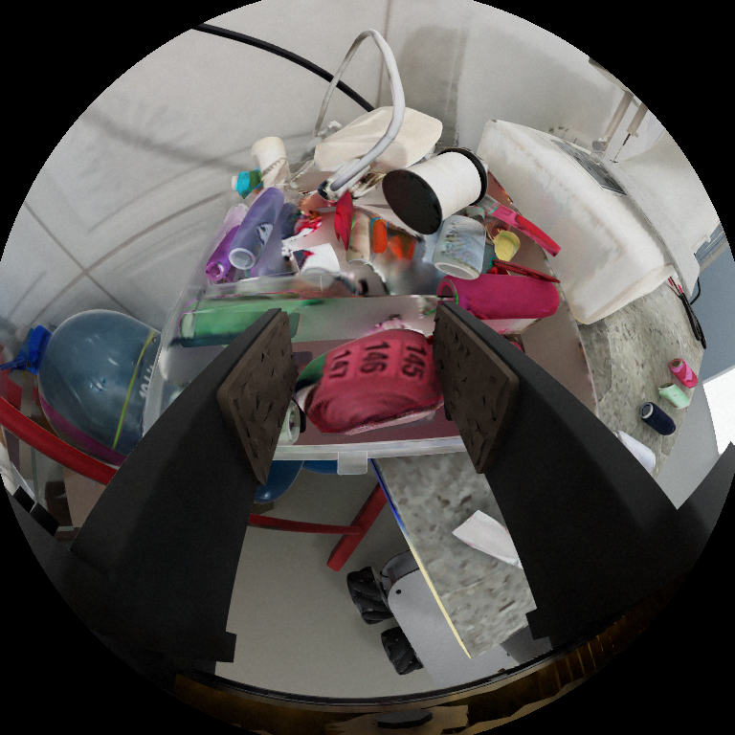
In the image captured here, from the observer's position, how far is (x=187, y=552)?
0.072 feet

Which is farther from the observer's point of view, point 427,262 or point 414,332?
point 427,262

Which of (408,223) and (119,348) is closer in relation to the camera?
(408,223)

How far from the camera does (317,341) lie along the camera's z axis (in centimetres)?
11.7

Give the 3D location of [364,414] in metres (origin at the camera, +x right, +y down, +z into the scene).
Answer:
(-0.001, 0.013, 0.073)

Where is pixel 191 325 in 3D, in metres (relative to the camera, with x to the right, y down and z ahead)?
(-0.066, -0.016, 0.082)

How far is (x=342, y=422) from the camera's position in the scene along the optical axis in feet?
0.245

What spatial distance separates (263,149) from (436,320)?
14.5cm

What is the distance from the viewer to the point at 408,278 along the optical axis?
0.100 meters

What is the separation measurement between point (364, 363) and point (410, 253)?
0.055 meters

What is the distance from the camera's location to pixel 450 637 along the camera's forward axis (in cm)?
36.7

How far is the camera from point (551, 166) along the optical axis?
3.84 inches

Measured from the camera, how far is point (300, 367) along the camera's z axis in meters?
0.106

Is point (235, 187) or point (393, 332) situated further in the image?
point (235, 187)

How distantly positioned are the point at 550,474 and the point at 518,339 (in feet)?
0.367

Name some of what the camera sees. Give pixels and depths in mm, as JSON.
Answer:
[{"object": "large white spool", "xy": [424, 184], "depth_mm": 73}, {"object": "purple spool", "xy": [265, 212], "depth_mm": 89}, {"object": "magenta spool", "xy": [529, 298], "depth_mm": 84}, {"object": "red rod", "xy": [87, 468], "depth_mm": 131}, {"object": "white cable", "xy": [400, 107], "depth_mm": 46}, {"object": "red seam ripper", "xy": [549, 242], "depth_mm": 92}]

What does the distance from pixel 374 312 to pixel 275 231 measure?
60 mm

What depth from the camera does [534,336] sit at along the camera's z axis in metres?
0.113
